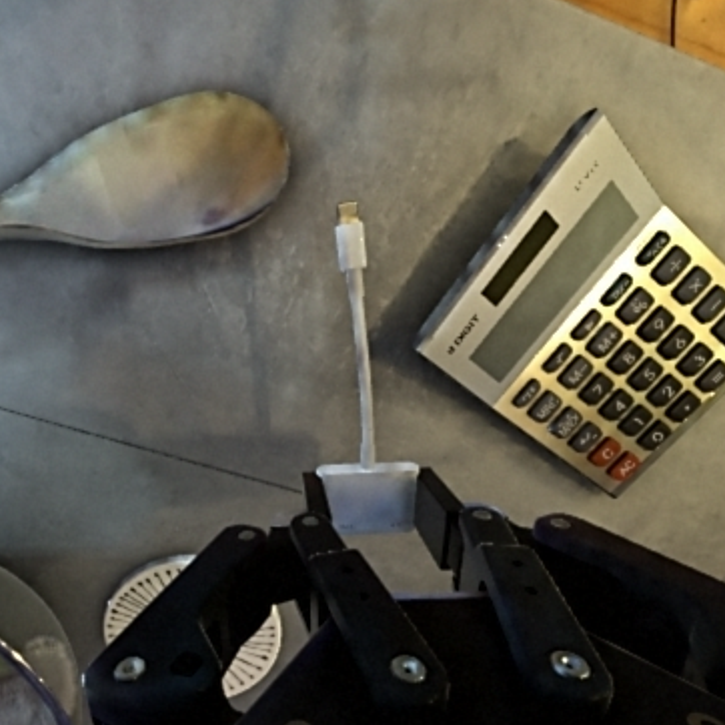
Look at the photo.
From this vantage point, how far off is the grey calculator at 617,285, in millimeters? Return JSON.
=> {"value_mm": 215}
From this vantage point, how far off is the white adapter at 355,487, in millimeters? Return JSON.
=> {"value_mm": 154}
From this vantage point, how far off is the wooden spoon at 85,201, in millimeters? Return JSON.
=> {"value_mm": 173}
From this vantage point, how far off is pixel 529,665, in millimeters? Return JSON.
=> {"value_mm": 66}
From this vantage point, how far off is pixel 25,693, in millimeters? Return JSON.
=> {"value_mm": 189}
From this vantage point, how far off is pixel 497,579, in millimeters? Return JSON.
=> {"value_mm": 88}
